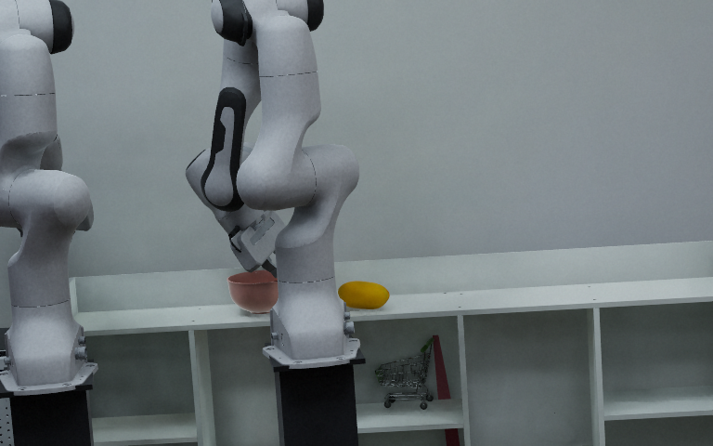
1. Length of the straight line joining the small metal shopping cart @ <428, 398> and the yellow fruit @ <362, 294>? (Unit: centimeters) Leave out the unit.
32
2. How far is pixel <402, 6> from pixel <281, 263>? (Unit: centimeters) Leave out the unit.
77
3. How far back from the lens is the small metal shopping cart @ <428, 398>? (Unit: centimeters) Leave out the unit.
393
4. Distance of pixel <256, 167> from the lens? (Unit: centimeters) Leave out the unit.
330
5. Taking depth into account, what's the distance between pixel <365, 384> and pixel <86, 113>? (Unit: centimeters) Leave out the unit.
85
